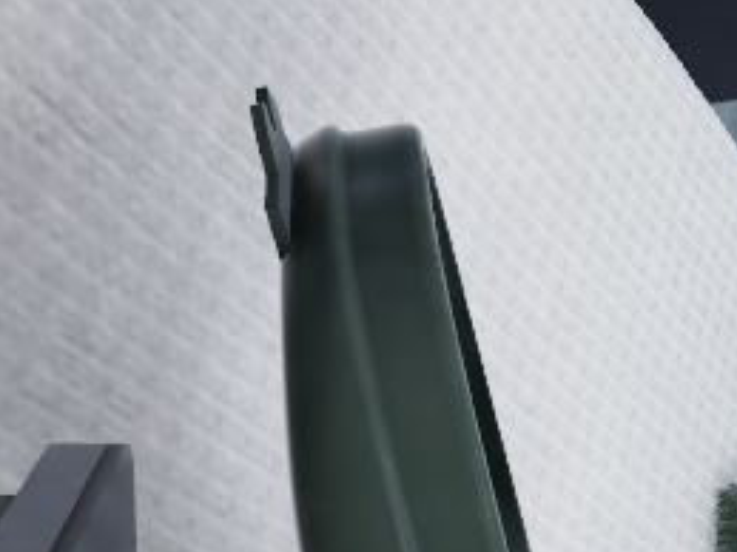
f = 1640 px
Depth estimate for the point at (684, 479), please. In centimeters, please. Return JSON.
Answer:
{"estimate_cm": 55.7}
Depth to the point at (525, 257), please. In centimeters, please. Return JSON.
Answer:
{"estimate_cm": 48.1}
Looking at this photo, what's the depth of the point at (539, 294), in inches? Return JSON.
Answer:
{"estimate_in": 19.2}
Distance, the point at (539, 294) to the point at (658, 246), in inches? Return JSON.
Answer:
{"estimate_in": 3.2}
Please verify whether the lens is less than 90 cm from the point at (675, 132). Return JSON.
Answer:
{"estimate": true}
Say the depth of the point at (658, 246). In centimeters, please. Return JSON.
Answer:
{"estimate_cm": 55.1}
